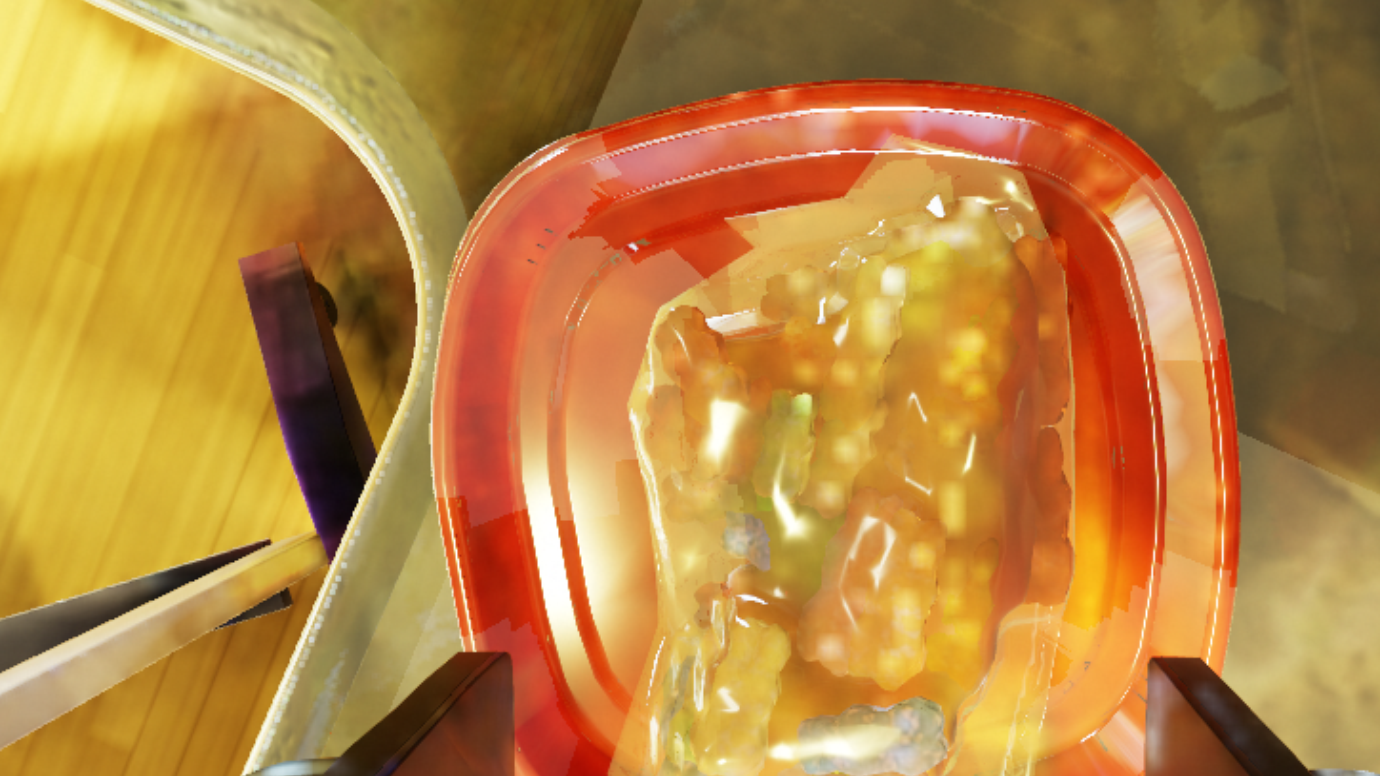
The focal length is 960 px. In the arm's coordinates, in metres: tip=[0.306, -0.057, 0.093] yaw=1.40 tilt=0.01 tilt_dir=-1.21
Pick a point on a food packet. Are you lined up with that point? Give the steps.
Food packet: at (872, 601)
Going straight down, the gripper lands at: (830, 617)
Offset right in the image ≈ 0.008 m
Offset up in the image ≈ 0.003 m
Image right, in the arm's axes = (cos(yaw), sin(yaw)) = (cos(1.40), sin(1.40)) = (0.170, 0.985)
Image up, in the arm's axes = (-sin(yaw), cos(yaw)) = (-0.985, 0.170)
Move = offset right × image right + offset up × image up = 0.008 × (0.170, 0.985) + 0.003 × (-0.985, 0.170) = (-0.002, 0.008) m
Target = tip + move = (0.306, -0.057) + (-0.002, 0.008) = (0.304, -0.049) m
Length of the move = √((-0.002)² + 0.008²) = 0.008 m
Lined up (within 0.02 m)? 0.008 < 0.02, so yes
